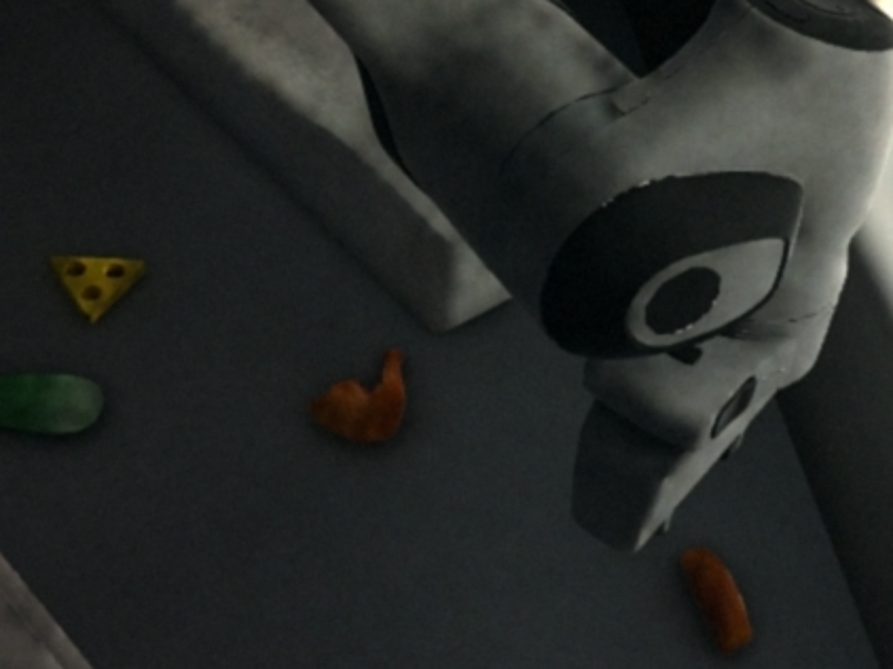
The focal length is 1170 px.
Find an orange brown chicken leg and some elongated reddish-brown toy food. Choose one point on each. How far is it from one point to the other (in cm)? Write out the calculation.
Orange brown chicken leg: at (335, 407), depth ~ 67.6 cm
Elongated reddish-brown toy food: at (737, 634), depth ~ 64.8 cm
Offset across the image ~ 26.0 cm
Depth offset = 67.6 - 64.8 = 2.8 cm
Straight-line distance = sqrt(offset across the image**2 + depth offset**2) = sqrt(26.0**2 + 2.8**2) = 26.2 cm
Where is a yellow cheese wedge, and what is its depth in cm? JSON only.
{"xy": [108, 278], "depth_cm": 70.7}
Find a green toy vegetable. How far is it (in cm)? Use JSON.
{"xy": [34, 411], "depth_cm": 63.4}
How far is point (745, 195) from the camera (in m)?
0.428
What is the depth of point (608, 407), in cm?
53.1
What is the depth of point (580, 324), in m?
0.430
